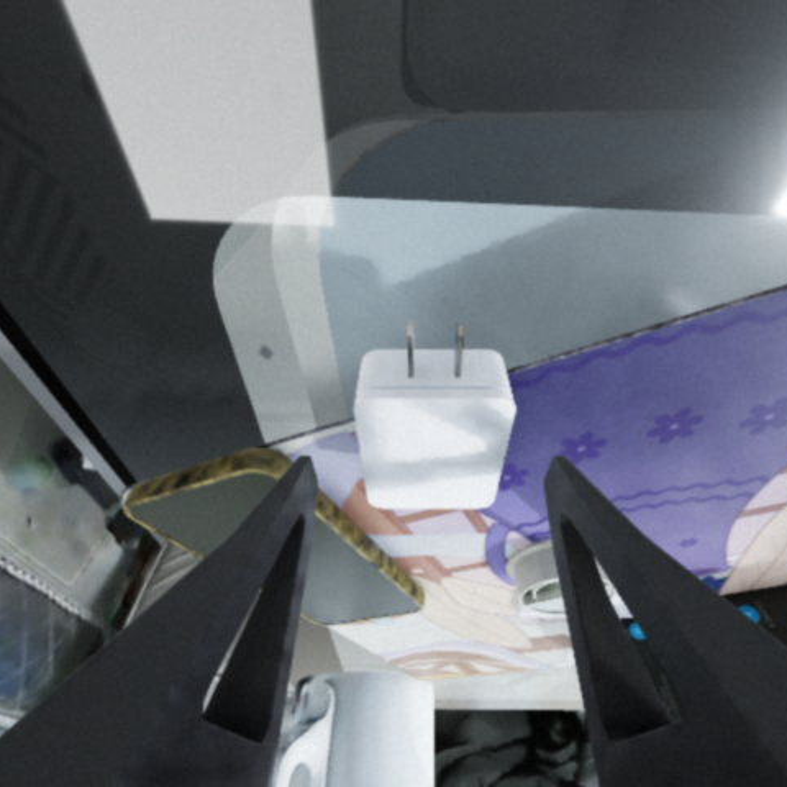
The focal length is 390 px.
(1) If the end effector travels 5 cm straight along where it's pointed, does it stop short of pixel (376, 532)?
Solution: no
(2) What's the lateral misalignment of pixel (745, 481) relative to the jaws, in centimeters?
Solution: right 13.6 cm
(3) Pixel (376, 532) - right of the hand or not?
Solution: no
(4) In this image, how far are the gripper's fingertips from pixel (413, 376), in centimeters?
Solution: roughly 2.8 cm
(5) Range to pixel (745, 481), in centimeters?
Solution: roughly 16.6 cm
